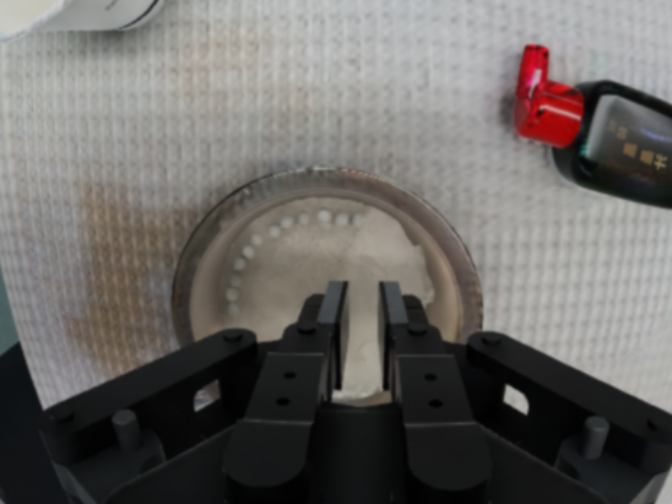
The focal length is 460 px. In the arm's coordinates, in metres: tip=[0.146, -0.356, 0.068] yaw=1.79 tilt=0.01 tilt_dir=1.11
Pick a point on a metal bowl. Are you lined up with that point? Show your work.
Metal bowl: pixel (222, 223)
Spot straight below the gripper: (363, 266)
Offset right in the picture: about -0.056 m
Offset up in the picture: about 0.024 m
Picture right, in the arm's axes = (cos(yaw), sin(yaw)) = (cos(1.79), sin(1.79)) = (-0.217, 0.976)
Picture up, in the arm's axes = (-sin(yaw), cos(yaw)) = (-0.976, -0.217)
Move = offset right * picture right + offset up * picture up = -0.056 * (-0.217, 0.976) + 0.024 * (-0.976, -0.217) = (-0.011, -0.060) m
Target = tip + move = (0.146, -0.356) + (-0.011, -0.060) = (0.135, -0.416) m
Length of the move = sqrt((-0.011)^2 + (-0.060)^2) = 0.061 m
Lined up (within 0.02 m)? 0.061 >= 0.02, so no
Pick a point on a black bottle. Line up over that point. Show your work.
Black bottle: pixel (619, 126)
Spot straight below the gripper: (363, 266)
Offset right in the picture: about 0.108 m
Offset up in the picture: about 0.067 m
Picture right, in the arm's axes = (cos(yaw), sin(yaw)) = (cos(1.79), sin(1.79)) = (-0.217, 0.976)
Picture up, in the arm's axes = (-sin(yaw), cos(yaw)) = (-0.976, -0.217)
Move = offset right * picture right + offset up * picture up = 0.108 * (-0.217, 0.976) + 0.067 * (-0.976, -0.217) = (-0.089, 0.091) m
Target = tip + move = (0.146, -0.356) + (-0.089, 0.091) = (0.057, -0.265) m
Length of the move = sqrt((-0.089)^2 + 0.091^2) = 0.127 m
Lined up before moving (within 0.02 m)? 0.127 >= 0.02, so no
